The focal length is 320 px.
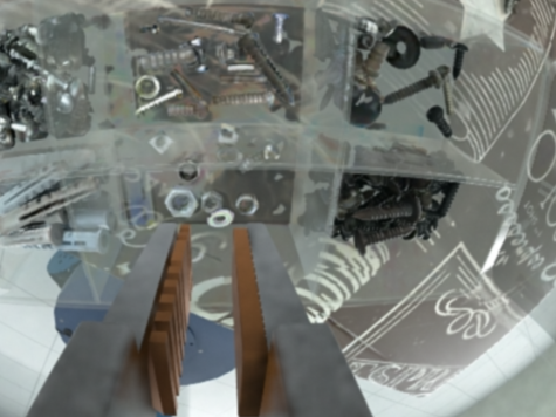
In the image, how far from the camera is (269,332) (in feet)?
0.124

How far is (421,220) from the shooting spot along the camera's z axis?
4.39 inches

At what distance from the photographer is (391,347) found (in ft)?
0.569

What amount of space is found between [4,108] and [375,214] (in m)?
0.119

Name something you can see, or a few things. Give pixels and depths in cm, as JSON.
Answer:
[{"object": "nut", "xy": [192, 199], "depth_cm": 10.3}]

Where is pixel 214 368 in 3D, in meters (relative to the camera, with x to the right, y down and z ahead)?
(-0.177, 0.472, 0.850)

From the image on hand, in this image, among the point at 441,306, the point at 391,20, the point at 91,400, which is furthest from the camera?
the point at 441,306

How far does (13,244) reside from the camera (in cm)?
8.2

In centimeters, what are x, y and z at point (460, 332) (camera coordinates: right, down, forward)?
(12.6, 7.6, 18.1)

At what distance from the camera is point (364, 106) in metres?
0.093

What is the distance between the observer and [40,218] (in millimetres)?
83

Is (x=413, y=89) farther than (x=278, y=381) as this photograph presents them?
Yes

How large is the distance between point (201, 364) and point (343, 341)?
813mm

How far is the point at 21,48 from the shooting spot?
0.194ft

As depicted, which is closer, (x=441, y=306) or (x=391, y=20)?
(x=391, y=20)

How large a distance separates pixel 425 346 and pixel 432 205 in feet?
0.392

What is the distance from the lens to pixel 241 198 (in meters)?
0.107
